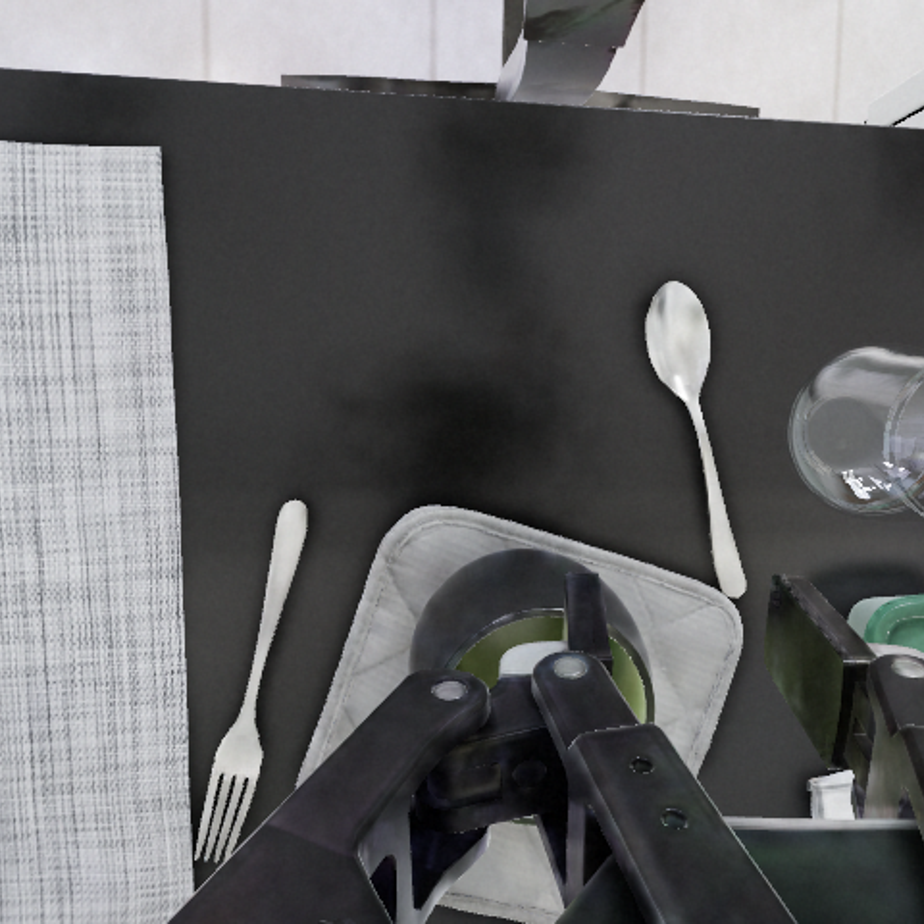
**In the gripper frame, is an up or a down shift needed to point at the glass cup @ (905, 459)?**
Down

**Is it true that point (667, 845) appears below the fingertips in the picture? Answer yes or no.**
Yes

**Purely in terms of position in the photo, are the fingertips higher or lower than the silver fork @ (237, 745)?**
Higher

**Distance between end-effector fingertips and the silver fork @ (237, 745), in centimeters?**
31.3 cm

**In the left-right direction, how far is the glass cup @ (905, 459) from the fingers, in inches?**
6.6 in right

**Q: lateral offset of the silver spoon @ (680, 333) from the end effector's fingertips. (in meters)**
0.045 m right

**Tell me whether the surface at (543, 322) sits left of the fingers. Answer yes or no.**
Yes

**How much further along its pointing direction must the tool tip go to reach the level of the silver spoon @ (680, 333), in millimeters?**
255 mm

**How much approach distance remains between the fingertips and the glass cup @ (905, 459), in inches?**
9.7 in

